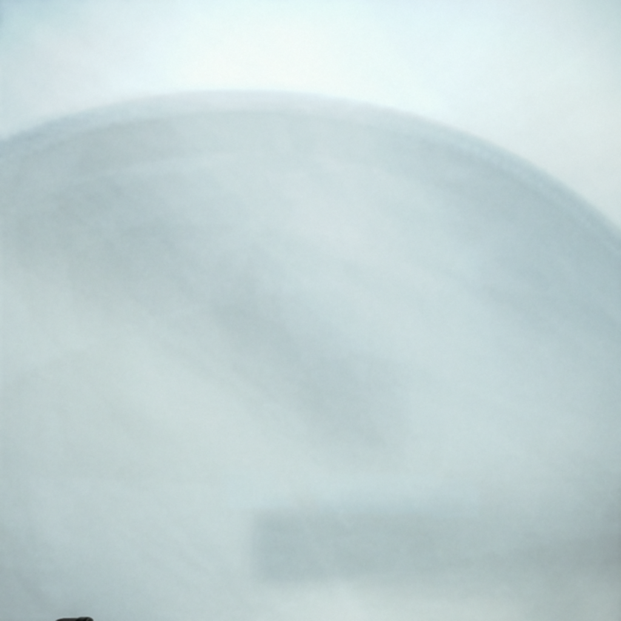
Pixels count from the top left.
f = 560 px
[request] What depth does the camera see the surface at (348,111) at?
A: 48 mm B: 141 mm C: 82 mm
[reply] C
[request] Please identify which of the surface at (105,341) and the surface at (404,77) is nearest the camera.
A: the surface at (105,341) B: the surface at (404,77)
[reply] B
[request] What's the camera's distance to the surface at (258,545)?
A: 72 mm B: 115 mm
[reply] B
